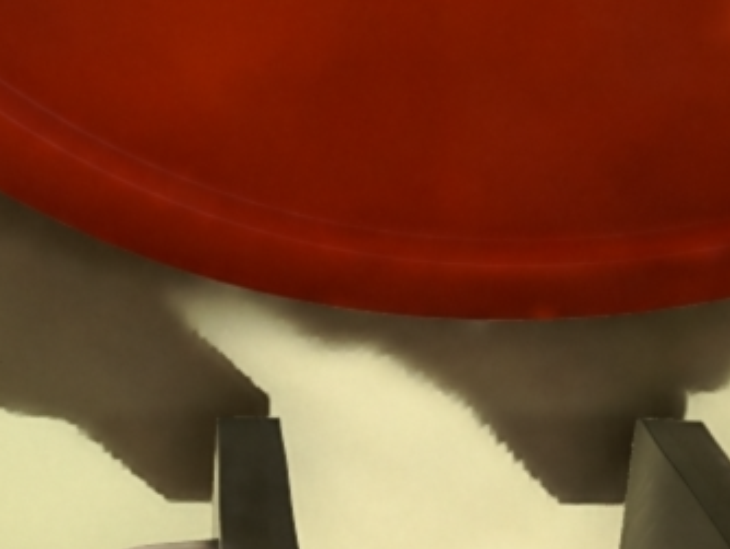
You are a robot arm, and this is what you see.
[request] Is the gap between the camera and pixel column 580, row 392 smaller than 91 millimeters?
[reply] Nope
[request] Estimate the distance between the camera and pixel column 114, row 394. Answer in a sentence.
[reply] I'd estimate 162 millimeters.
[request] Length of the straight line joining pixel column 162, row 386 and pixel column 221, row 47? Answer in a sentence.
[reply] I'd say 50 millimeters.
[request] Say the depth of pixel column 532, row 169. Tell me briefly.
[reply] 134 millimeters from the camera.
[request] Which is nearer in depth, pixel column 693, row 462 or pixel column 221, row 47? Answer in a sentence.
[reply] Pixel column 221, row 47 is closer.
